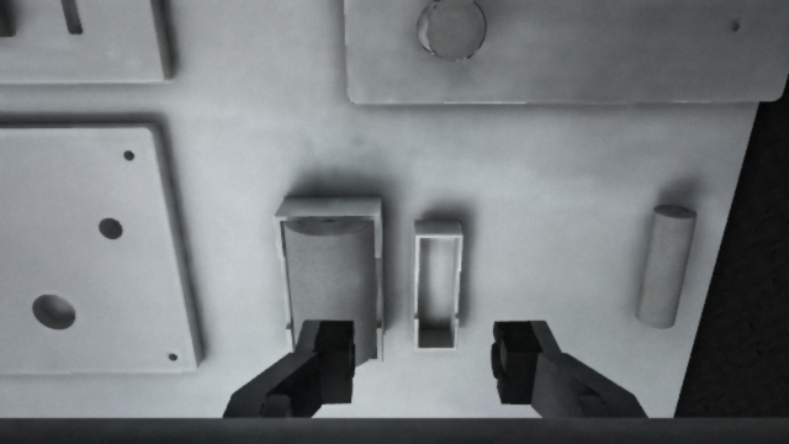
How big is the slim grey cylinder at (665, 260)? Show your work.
True size ≈ 5.2 cm
Endpoints: (652, 327), (676, 205)
Size in pixels = √((676 - 652)² + (327 - 205)²) = 124 px
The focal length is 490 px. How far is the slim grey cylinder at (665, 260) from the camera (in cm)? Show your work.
Depth = focal length · true size / size in pixels = 490 · 5.2 / 124 = 20.5 cm
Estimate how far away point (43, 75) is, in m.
0.169
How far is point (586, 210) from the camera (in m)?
0.199
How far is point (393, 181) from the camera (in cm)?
19.4
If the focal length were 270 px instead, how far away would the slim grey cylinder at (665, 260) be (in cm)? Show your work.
Depth = focal length · true size / size in pixels = 270 · 5.2 / 124 = 11.3 cm
